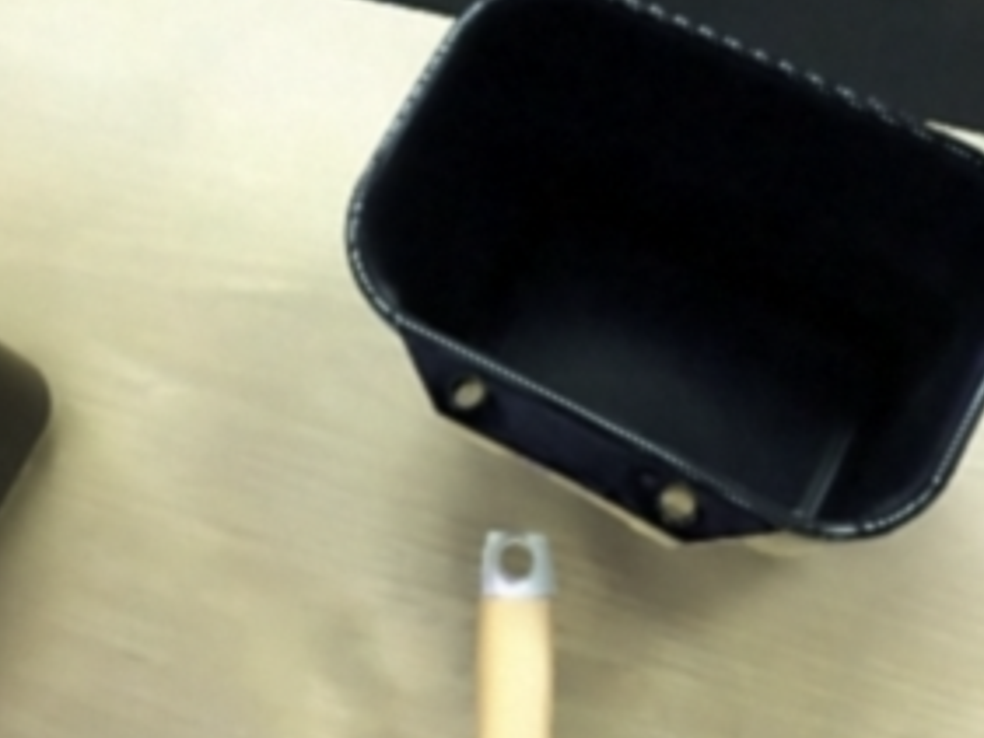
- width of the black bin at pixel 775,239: 19.3cm.
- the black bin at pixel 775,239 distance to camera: 49.2cm.
